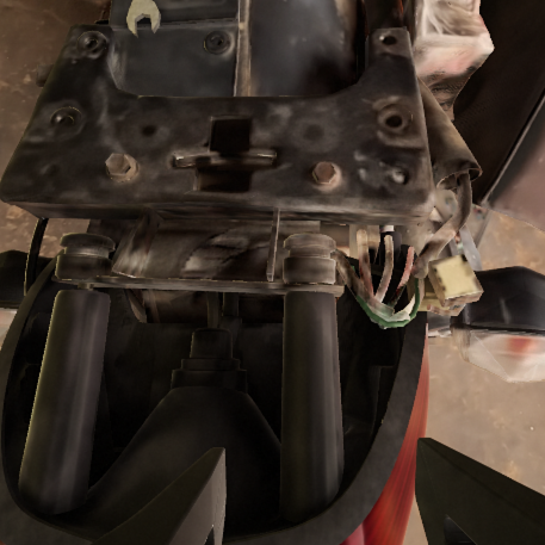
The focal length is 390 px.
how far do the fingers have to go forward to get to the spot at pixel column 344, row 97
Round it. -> 0.12 m.
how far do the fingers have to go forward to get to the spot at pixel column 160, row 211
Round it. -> 0.11 m.
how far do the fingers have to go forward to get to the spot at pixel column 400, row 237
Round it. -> 0.15 m.
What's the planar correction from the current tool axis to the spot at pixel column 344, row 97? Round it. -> Right by 0.02 m / up by 0.10 m.
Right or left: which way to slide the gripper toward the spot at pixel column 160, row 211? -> Left.
